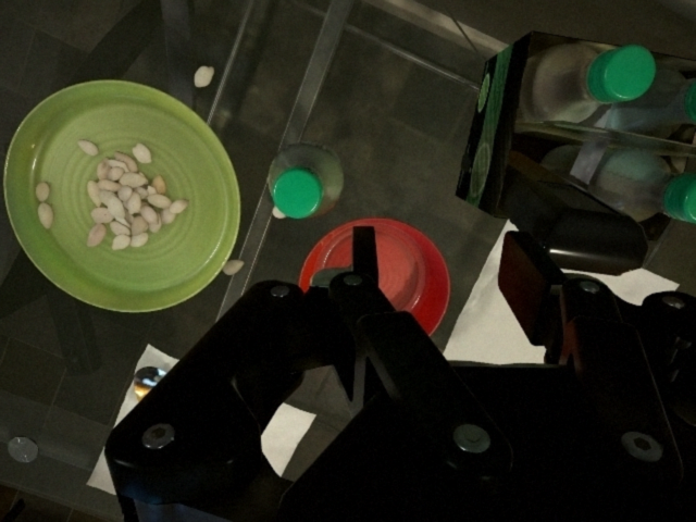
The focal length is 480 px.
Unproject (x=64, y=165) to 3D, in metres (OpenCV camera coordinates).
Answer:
(-0.232, -0.078, 0.391)

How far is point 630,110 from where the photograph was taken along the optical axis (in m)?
0.28

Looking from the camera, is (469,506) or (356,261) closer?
(469,506)

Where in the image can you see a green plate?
[174,255]

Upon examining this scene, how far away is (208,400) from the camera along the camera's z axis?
8.2cm

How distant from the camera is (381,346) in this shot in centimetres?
9.0

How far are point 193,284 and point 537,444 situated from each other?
14.66 inches

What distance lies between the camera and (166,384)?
86mm

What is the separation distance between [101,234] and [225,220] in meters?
0.10

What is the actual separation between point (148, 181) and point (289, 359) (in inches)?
12.80

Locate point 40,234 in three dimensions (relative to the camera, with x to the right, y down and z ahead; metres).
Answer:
(-0.258, -0.022, 0.402)

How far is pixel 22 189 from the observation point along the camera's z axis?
0.39 metres

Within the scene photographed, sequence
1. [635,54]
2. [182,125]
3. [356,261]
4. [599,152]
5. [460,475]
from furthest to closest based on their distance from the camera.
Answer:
[182,125], [599,152], [635,54], [356,261], [460,475]

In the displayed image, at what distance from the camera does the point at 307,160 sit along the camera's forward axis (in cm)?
28.3

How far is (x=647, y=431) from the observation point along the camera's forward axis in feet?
0.24

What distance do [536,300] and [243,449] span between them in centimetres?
9.6

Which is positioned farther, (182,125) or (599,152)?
(182,125)

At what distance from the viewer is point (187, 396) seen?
8.3 cm
